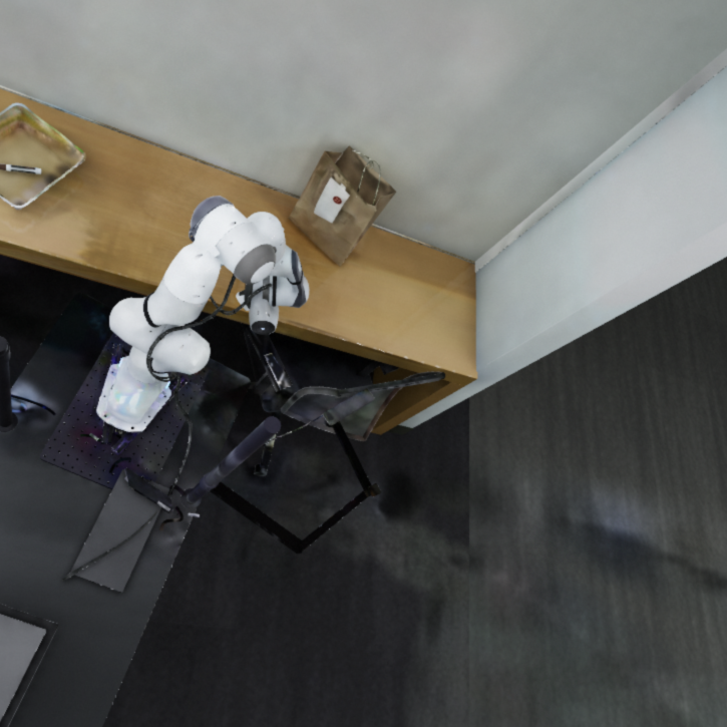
1. How far away does point (x=459, y=202) sit from the point where this was shot? Measure in metres. Number only.
2.29
2. How far off is point (x=20, y=159) from whoever took this picture? Measure in metres. Number only.
1.89
3. Work out how far the brown paper bag at pixel (x=355, y=200) is from the camera's viewpoint. Measure in metres. Number only.
2.05
4. Quick one: point (x=202, y=636) or point (x=139, y=422), which is farther out from the camera?
point (x=202, y=636)
5. What is the depth value of point (x=325, y=323)? Measure in metres. Number only.
2.16
6. What's the depth to point (x=152, y=724)? Measure in metres. Number only.
2.19
7. Please tell me the depth of point (x=361, y=264) as seen from the camera. Measure in metres. Number only.
2.33
8. I want to know how far point (x=202, y=636) is from the brown paper bag at pixel (x=355, y=200). Measure in metres. Number only.
1.71
